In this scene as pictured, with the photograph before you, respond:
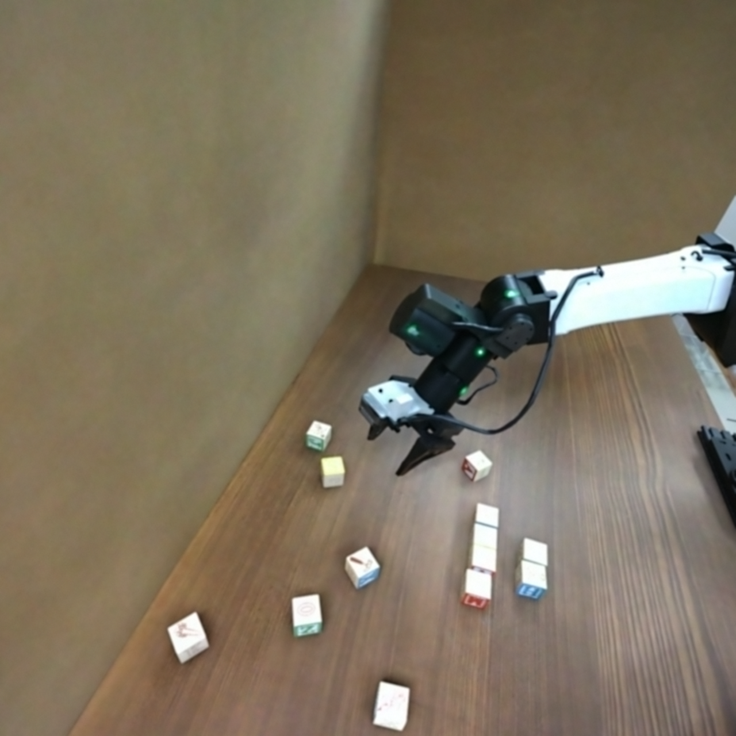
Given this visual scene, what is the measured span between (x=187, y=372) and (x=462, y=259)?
0.90 metres

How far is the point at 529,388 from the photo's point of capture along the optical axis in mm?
902

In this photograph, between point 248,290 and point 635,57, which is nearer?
point 248,290

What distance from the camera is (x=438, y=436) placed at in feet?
1.79

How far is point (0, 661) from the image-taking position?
1.098 feet

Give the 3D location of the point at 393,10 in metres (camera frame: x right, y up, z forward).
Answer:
(0.052, 0.726, 0.926)

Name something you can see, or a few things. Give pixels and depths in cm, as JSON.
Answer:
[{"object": "white cube", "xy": [474, 581], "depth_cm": 55.6}]

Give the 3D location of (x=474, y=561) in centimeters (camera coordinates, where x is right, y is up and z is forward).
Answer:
(13.5, -24.5, 57.7)

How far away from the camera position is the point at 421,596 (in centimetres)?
56.6

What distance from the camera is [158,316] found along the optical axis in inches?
16.60

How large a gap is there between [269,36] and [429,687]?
2.386ft

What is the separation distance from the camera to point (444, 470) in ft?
2.37

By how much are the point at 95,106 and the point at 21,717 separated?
47.2 centimetres

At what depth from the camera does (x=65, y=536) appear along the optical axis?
370 millimetres

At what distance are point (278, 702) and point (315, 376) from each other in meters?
0.52

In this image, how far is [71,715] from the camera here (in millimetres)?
431

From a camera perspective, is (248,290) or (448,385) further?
(248,290)

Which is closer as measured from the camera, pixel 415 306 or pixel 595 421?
pixel 415 306
